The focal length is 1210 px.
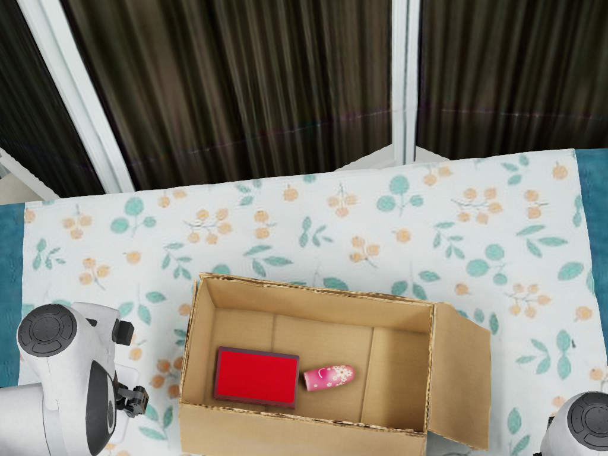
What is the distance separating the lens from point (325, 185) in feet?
6.606

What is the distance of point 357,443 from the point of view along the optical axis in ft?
5.585

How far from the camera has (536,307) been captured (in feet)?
6.254

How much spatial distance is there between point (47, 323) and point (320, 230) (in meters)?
0.676

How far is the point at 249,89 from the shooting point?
2.209 meters

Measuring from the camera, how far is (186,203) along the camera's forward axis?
2016mm

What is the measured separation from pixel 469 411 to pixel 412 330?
180mm

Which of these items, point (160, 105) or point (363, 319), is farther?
point (160, 105)

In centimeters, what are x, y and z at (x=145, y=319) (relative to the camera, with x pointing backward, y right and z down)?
(-194.0, -25.3, 14.6)

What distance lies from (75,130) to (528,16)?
0.792 m

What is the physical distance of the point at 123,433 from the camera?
1.678 metres

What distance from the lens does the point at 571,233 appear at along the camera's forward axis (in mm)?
1952

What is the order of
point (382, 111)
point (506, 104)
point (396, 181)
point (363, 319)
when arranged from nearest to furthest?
point (363, 319) < point (396, 181) < point (506, 104) < point (382, 111)

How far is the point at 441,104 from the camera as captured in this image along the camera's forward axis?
2461 millimetres

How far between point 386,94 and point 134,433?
0.943 m

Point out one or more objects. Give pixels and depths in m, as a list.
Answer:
- red rectangular box (272, 389): 1.857 m
- small pink flowered container (321, 374): 1.846 m

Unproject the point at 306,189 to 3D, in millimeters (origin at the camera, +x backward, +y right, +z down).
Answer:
(-2013, 4, -63)

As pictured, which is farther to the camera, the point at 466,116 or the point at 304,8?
the point at 466,116
